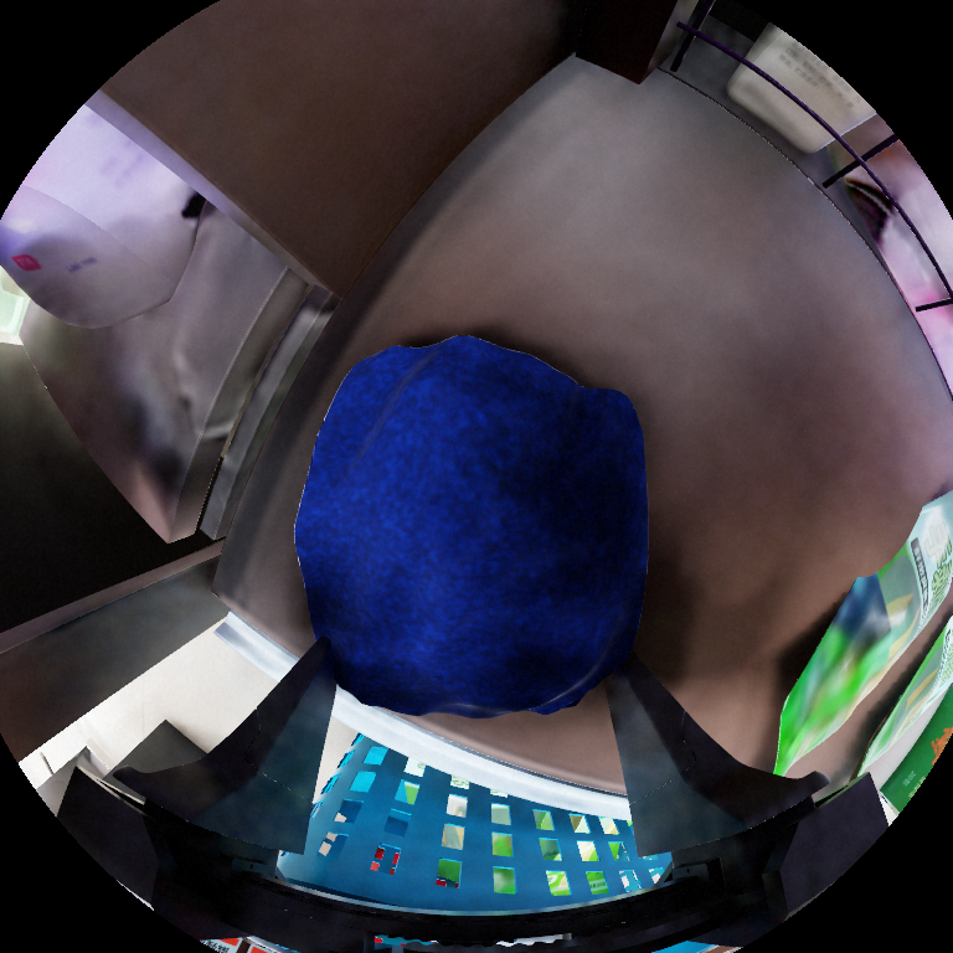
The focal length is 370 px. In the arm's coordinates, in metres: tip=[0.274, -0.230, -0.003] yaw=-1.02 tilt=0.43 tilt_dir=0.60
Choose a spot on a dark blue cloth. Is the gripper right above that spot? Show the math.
Dark blue cloth: at (457, 494)
Spot straight below the gripper: (471, 645)
Offset right in the image ~ -0.002 m
Offset up in the image ~ 0.053 m
Image right, in the arm's axes = (cos(yaw), sin(yaw)) = (cos(-1.02), sin(-1.02)) = (0.523, -0.852)
Image up, in the arm's axes = (-sin(yaw), cos(yaw)) = (0.852, 0.523)
Move = offset right * image right + offset up * image up = -0.002 * (0.523, -0.852) + 0.053 * (0.852, 0.523) = (0.044, 0.029) m
Target = tip + move = (0.274, -0.230) + (0.044, 0.029) = (0.318, -0.201) m
Distance to move = sqrt(0.044**2 + 0.029**2) = 0.053 m
Lined up (within 0.02 m)? 0.053 >= 0.02, so no
